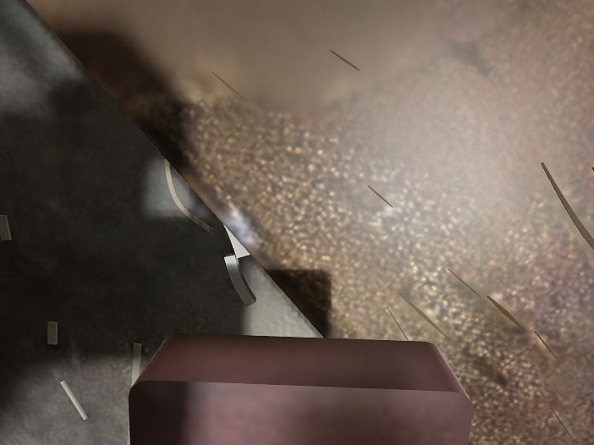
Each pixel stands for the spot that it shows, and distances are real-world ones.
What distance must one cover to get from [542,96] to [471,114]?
20 millimetres

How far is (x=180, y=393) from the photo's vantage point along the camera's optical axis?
0.200ft

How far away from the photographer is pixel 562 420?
0.418 ft

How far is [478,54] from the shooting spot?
105mm

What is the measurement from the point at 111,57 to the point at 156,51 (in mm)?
13

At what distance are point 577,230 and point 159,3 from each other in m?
0.14

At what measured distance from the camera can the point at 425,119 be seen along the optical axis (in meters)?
0.11

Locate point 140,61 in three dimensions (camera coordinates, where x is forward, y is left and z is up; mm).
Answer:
(107, 45, 46)

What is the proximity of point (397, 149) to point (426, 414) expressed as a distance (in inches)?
2.87

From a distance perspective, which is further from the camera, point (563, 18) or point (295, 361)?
point (563, 18)

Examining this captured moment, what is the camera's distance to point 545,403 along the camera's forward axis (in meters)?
0.13

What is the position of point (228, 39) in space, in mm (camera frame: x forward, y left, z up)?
(106, 19, 51)

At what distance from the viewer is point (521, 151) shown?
11.0cm

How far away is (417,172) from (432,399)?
0.226 ft

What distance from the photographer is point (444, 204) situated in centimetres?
11.4

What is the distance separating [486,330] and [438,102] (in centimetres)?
7.3

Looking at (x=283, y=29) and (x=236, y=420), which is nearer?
(x=236, y=420)

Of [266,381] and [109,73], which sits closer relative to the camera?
[266,381]

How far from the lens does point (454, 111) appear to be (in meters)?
0.11

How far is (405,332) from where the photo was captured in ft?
0.40

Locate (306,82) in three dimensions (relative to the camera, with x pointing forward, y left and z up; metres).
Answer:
(0.108, -0.003, 0.040)
